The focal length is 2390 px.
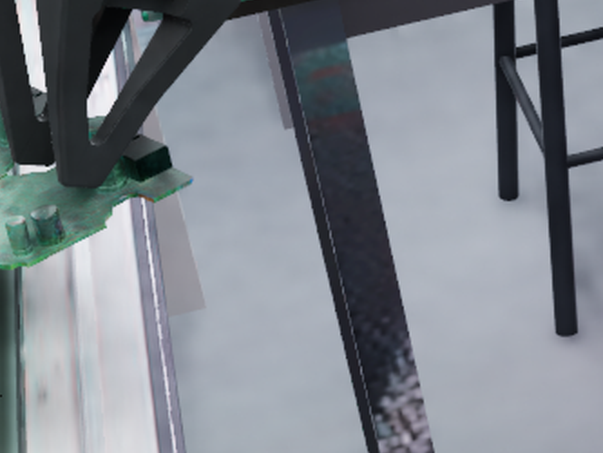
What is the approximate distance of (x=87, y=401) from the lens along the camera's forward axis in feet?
2.537

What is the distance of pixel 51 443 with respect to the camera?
0.744 metres

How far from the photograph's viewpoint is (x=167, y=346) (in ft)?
2.883

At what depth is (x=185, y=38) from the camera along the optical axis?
0.743 m

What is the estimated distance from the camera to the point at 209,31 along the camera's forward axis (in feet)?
2.447

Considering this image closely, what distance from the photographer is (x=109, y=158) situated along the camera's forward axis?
0.752 metres

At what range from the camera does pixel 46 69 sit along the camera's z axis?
73.2 cm

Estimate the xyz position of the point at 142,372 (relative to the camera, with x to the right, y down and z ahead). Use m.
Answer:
(-0.051, 0.047, 0.769)

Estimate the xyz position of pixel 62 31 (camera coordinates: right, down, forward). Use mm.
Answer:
(-71, -58, 716)

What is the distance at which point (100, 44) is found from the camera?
0.778 m

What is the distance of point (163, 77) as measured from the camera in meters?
0.748

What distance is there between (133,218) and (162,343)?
47 mm

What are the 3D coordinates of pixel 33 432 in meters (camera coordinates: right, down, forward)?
(-0.084, 0.064, 0.752)
